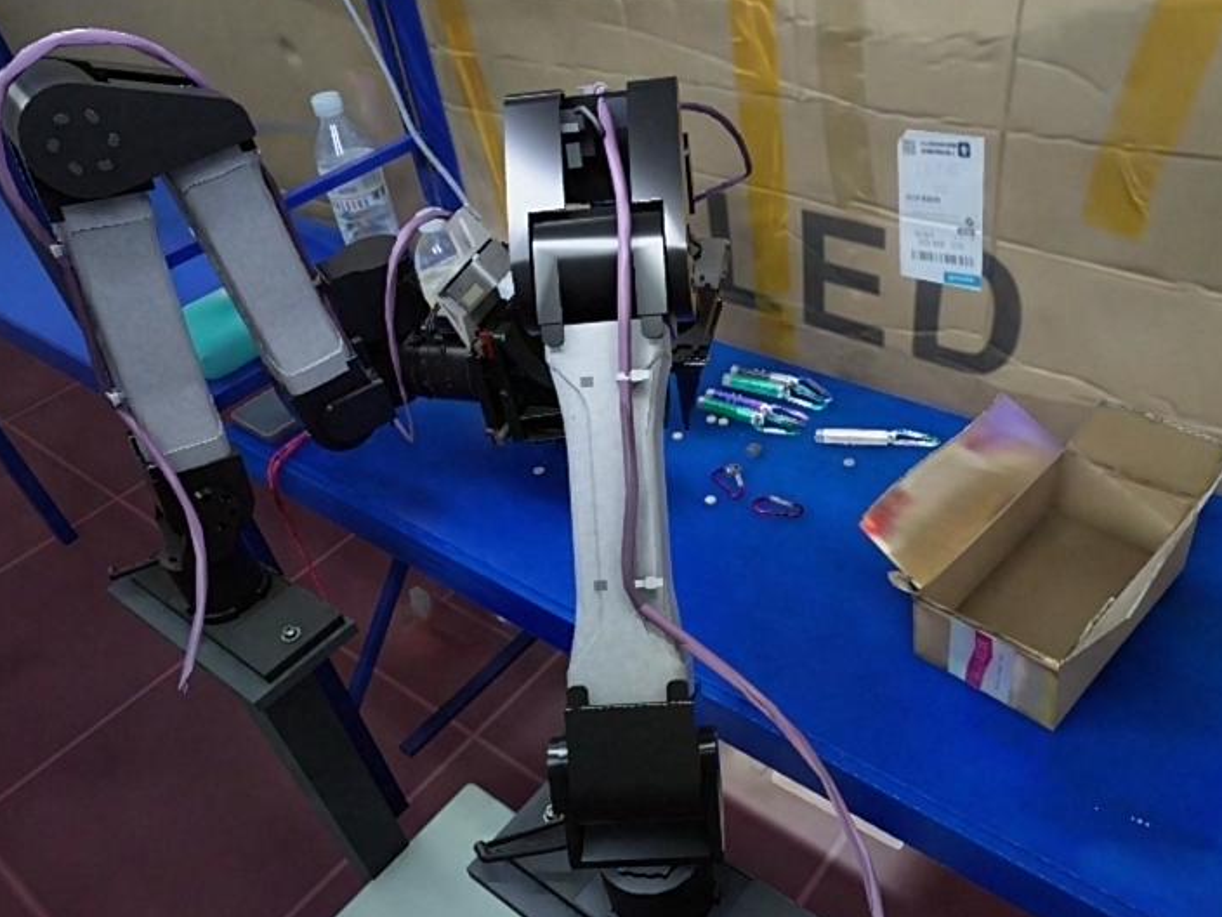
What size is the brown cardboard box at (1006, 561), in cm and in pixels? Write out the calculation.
True size ≈ 24.1 cm
Endpoints: (927, 661), (1131, 406)
Size in the image = √((1131 − 927)² + (661 − 406)²) = 327 px
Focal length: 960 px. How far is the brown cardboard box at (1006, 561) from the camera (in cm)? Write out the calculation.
Distance from the camera = focal length × true size ÷ size in the image = 960 × 24.1 ÷ 327 = 70.8 cm
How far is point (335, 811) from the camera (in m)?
0.962
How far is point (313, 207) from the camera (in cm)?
138.8
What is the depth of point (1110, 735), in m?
0.636
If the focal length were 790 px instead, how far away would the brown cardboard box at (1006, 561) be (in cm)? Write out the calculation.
Distance from the camera = focal length × true size ÷ size in the image = 790 × 24.1 ÷ 327 = 58.2 cm
